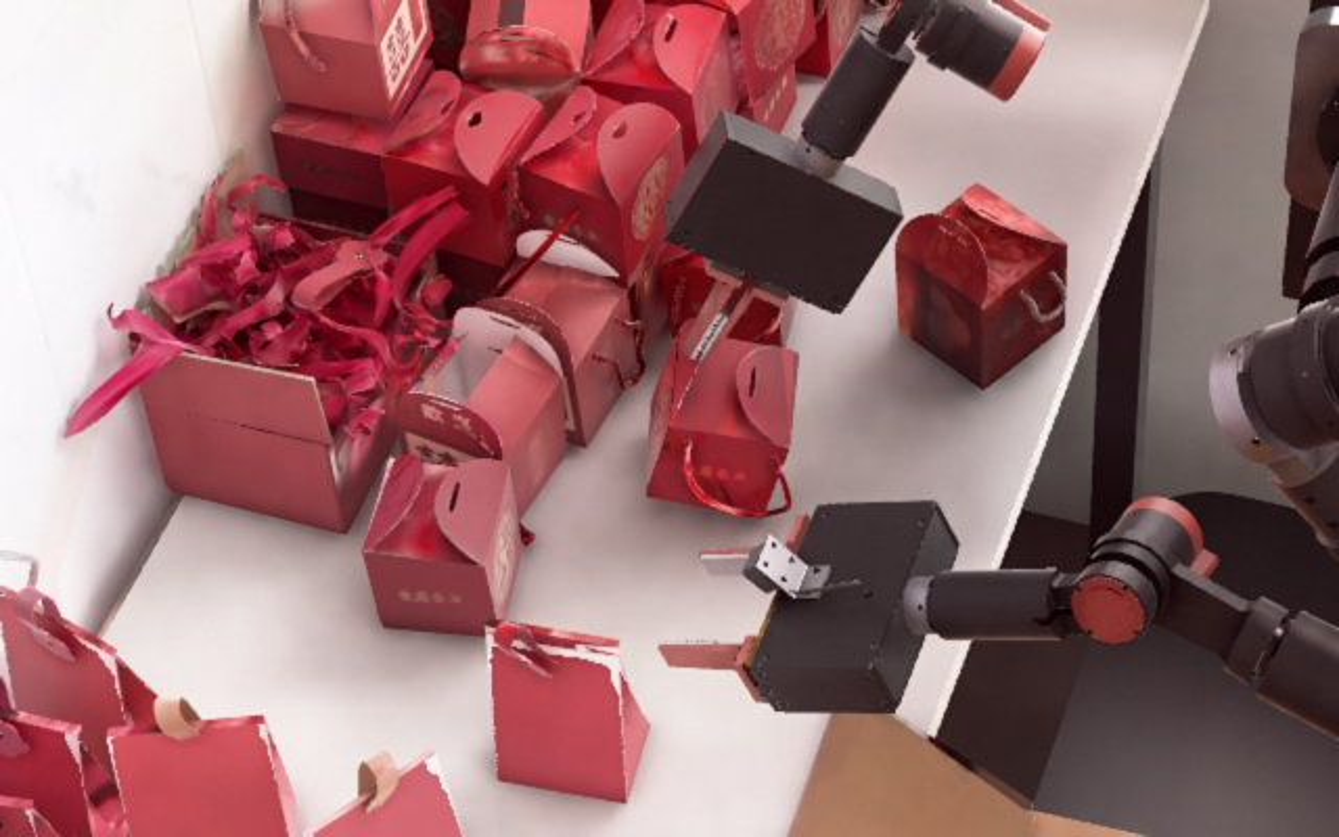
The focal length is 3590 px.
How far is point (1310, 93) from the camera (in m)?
2.112
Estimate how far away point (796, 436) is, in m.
2.665
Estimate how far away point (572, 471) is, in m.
2.655
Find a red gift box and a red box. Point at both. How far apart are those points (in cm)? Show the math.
Red gift box: pixel (727, 440), depth ≈ 254.8 cm
Red box: pixel (423, 559), depth ≈ 249.6 cm
Gap in the image plane ≈ 22.7 cm
Depth gap = 254.8 - 249.6 = 5.2 cm
Total distance = √(gap in the image plane² + depth gap²) = √(22.7² + 5.2²) = 23.3 cm
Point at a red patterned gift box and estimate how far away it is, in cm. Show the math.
Location: (992, 260)
Edge pixels: (930, 351), (1027, 215)
Size in pixels = √((1027 - 930)² + (351 - 215)²) = 167 px
Physical size ≈ 12.8 cm
Depth = focal length · physical size / size in pixels = 3590 · 12.8 / 167 = 275.2 cm
